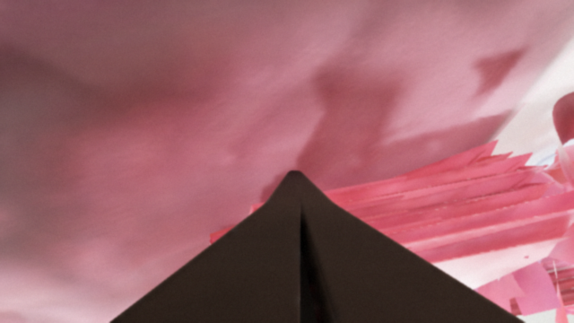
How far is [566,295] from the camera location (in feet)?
0.71

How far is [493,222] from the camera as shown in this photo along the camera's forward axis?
0.10m

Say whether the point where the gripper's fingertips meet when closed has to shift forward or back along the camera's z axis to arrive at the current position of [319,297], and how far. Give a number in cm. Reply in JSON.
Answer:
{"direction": "back", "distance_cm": 5.8}

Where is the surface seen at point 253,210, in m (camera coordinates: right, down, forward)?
(-0.012, 0.017, 0.087)

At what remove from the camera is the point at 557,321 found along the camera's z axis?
121mm

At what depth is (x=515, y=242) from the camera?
0.323 feet

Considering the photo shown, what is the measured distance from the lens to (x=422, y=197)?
10.2 centimetres

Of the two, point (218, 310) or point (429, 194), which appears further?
point (429, 194)

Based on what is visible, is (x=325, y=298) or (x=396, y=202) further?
(x=396, y=202)

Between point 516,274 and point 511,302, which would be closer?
point 516,274

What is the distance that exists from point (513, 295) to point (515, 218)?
0.05m

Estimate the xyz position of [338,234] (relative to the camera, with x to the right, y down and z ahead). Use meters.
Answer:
(0.008, 0.011, 0.037)

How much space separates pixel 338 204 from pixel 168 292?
7.5 cm

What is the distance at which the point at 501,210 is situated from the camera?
0.307ft

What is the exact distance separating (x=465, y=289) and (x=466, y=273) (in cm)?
10.3

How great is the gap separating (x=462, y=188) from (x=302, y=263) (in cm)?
8.4

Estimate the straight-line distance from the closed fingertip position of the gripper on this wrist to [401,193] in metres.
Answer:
0.05

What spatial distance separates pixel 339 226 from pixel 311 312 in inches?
1.36

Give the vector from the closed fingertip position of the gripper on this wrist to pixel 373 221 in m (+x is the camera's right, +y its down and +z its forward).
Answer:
(0.030, 0.014, 0.006)

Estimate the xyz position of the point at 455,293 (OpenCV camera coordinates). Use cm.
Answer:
(1.7, 1.3, 2.4)

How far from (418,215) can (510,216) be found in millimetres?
39

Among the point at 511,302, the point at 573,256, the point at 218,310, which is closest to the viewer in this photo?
the point at 218,310

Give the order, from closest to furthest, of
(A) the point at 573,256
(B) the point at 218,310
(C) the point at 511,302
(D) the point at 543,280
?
(B) the point at 218,310 < (A) the point at 573,256 < (D) the point at 543,280 < (C) the point at 511,302

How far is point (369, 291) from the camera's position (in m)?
0.03

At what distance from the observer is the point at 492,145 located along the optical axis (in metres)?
0.12

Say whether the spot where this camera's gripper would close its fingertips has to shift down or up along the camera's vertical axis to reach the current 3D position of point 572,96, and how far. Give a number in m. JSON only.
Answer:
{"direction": "up", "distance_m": 0.038}

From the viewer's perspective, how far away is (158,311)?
2.2cm
